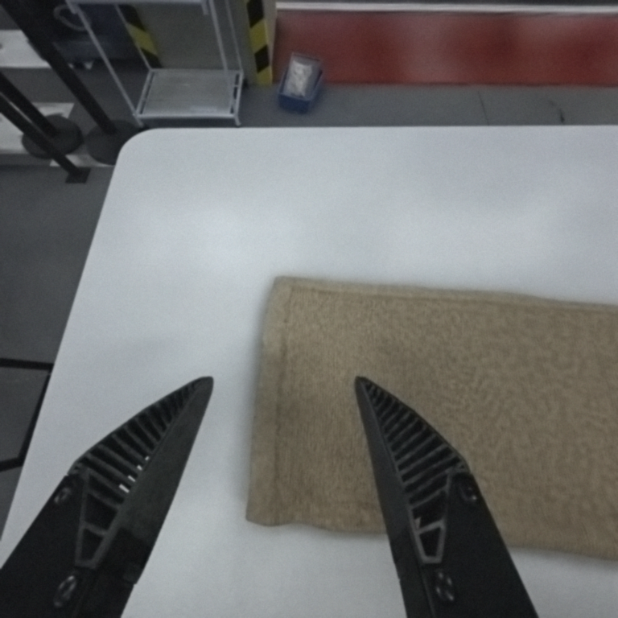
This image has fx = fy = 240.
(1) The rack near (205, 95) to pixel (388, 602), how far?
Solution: 1914 millimeters
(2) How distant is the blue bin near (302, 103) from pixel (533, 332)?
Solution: 1674 millimeters
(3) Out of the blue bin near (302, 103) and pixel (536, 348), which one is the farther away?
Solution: the blue bin near (302, 103)
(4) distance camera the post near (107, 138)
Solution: 1283 millimeters
